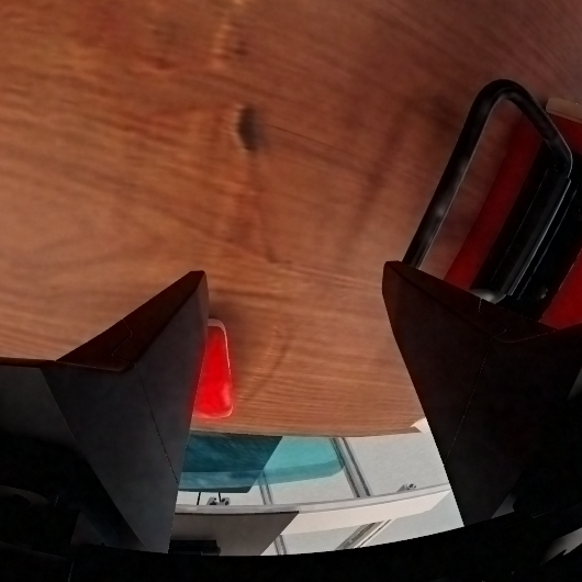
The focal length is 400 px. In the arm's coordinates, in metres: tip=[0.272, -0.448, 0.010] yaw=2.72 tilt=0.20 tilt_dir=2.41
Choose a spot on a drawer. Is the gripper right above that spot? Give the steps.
Drawer: at (532, 260)
Spot straight below the gripper: (256, 206)
Error right in the image ≈ 0.112 m
Error up in the image ≈ -0.017 m
Image right, in the arm's axes = (cos(yaw), sin(yaw)) = (cos(2.72), sin(2.72)) = (-0.912, 0.409)
Image up, in the arm's axes = (-sin(yaw), cos(yaw)) = (-0.409, -0.912)
Move = error right · image right + error up · image up = 0.112 · (-0.912, 0.409) + (-0.017) · (-0.409, -0.912) = (-0.095, 0.061) m
Goal = tip + move = (0.272, -0.448) + (-0.095, 0.061) = (0.177, -0.387) m
Distance to move = √((-0.095)² + 0.061²) = 0.113 m
Lined up (within 0.02 m)? 0.113 ≥ 0.02, so no
